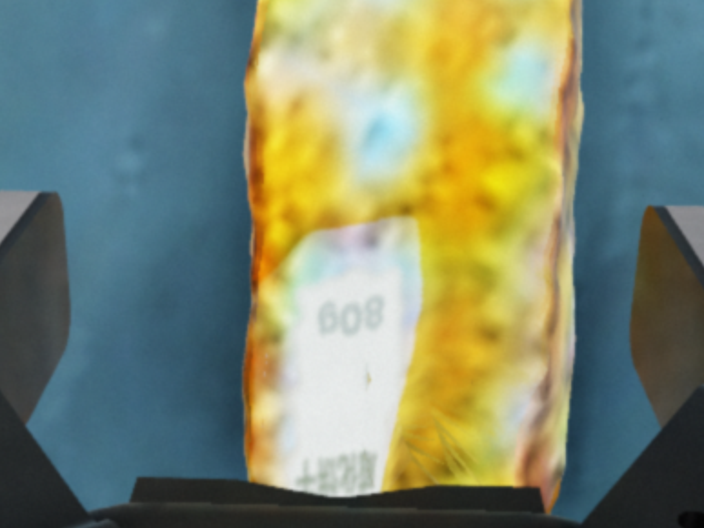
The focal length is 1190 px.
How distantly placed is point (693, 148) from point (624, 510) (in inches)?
5.91

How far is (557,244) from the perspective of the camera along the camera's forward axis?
0.19m

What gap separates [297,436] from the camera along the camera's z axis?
18.6 cm

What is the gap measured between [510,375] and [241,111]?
70mm

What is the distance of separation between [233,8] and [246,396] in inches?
2.88

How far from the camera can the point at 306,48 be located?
0.18m

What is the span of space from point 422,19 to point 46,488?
0.366ft

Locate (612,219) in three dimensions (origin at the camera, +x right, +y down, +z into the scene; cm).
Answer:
(4.8, -0.8, 21.8)

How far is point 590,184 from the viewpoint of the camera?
0.713 feet

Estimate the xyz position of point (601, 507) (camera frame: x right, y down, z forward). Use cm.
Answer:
(1.6, 1.6, 7.8)

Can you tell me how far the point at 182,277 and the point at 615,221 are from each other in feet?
0.26

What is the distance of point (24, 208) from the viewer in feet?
0.46

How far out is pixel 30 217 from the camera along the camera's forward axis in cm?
13.9

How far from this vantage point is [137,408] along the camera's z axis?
22.3cm

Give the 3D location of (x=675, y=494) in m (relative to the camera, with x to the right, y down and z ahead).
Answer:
(0.021, 0.015, 0.080)

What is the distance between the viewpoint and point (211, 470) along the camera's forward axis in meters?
0.22

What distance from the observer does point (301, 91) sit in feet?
0.58

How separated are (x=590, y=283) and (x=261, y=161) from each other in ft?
0.24
